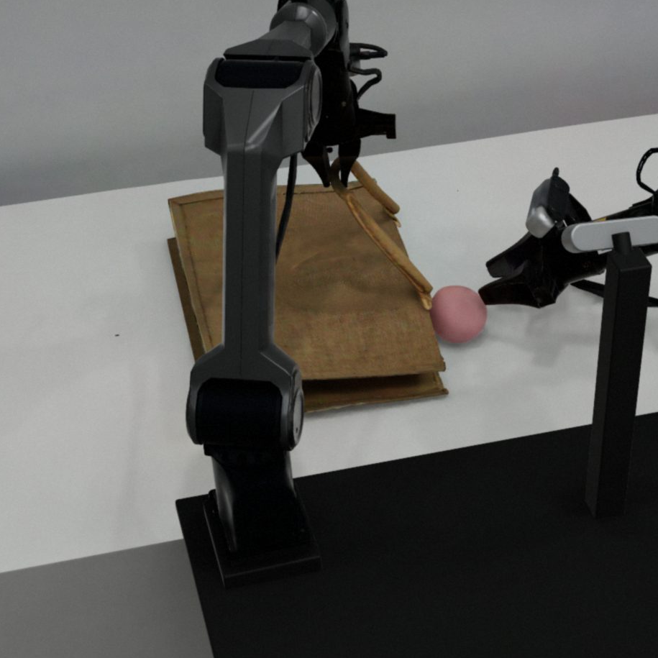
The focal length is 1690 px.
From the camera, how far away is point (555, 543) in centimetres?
158.3

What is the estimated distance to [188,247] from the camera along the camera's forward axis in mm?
2030

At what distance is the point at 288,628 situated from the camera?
1506mm

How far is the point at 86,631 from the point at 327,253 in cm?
53.6

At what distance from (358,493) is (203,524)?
0.507ft

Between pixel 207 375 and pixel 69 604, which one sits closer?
pixel 207 375

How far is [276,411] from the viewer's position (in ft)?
4.836

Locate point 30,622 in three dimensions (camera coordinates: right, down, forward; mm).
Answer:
(-305, 300, 1726)

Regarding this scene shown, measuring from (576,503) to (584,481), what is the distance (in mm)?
33

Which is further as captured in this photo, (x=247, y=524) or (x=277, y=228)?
(x=277, y=228)

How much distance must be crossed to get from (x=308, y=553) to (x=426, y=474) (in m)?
0.171

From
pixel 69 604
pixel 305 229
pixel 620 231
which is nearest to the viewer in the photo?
pixel 620 231

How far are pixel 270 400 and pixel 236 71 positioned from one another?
11.45 inches

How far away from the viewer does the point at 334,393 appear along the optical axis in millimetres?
1873

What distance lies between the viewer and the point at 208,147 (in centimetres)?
148.7

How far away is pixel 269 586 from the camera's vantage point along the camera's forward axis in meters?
1.549

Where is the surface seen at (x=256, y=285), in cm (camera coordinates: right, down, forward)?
(-6.3, -3.7, 146.5)

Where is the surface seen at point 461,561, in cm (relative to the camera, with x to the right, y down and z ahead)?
(12.3, 21.7, 156.7)

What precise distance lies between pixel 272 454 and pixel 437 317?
48.0cm

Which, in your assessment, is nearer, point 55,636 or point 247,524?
point 247,524

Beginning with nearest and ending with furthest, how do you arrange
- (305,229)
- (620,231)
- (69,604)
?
(620,231), (69,604), (305,229)

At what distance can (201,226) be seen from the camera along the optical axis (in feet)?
6.754

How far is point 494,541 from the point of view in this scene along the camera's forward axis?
5.207ft
